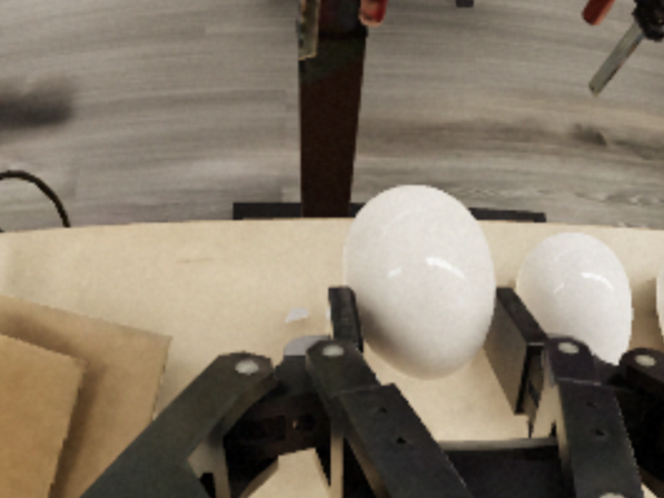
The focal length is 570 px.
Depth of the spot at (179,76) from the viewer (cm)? roughly 140.8 centimeters
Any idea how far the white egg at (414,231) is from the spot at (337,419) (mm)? roughly 68 millimeters
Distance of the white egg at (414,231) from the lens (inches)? roughly 6.0 inches
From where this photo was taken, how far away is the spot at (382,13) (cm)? roughly 53.2 centimeters
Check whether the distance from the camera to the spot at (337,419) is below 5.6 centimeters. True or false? false
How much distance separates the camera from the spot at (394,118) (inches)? roughly 54.3 inches
